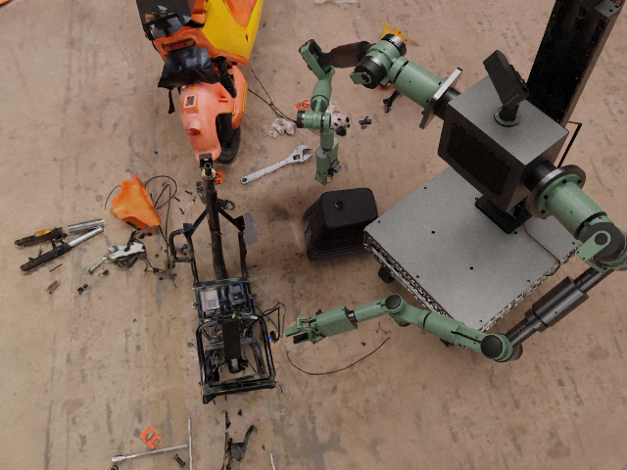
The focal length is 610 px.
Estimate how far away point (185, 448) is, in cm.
218.9
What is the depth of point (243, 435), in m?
2.203
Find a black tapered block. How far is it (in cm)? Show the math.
Pixel: (332, 238)
Opposite edges: (337, 190), (347, 258)
Apparent size = sqrt((347 - 337)^2 + (258 - 190)^2) = 69 px
Real size: about 28.9 cm
Distance = focal length * real size / apparent size = 610 * 28.9 / 69 = 255.5 cm
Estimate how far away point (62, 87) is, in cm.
311.5
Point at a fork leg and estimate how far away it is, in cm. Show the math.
Pixel: (35, 240)
Opposite edges: (14, 242), (63, 231)
Apparent size = sqrt((63 - 14)^2 + (242 - 231)^2) = 50 px
Real size: about 20.7 cm
Distance = focal length * real size / apparent size = 610 * 20.7 / 50 = 252.5 cm
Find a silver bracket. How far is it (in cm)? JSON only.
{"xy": [129, 257], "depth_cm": 256.5}
